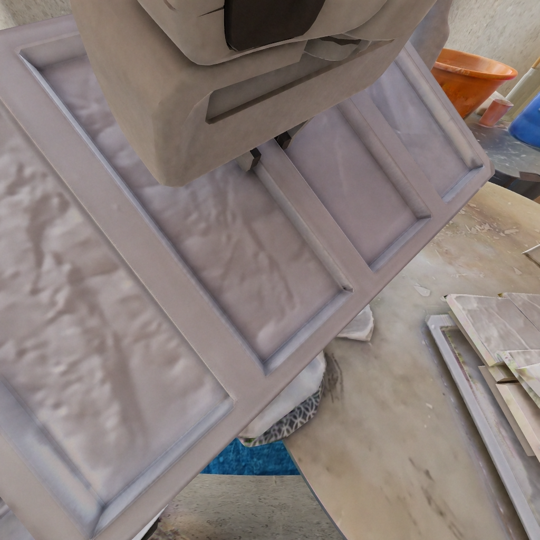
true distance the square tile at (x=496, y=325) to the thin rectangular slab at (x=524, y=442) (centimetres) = 14
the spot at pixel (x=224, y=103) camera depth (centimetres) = 9
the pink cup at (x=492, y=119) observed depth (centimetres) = 96
